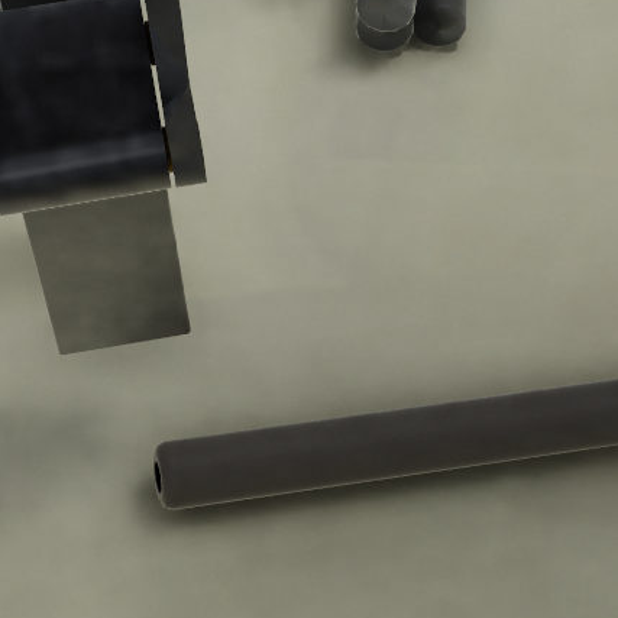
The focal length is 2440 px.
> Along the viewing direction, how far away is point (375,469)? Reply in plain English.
Relative to the camera, point (375,469) sits at a depth of 391 millimetres.
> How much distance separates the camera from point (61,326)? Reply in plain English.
The distance from the camera to point (61,326) comes out to 372 millimetres.
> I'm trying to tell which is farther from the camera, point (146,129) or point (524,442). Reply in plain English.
For point (146,129) versus point (524,442), the deeper object is point (524,442).
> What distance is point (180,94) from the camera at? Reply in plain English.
From the viewpoint of this photo, point (180,94) is 303 millimetres away.
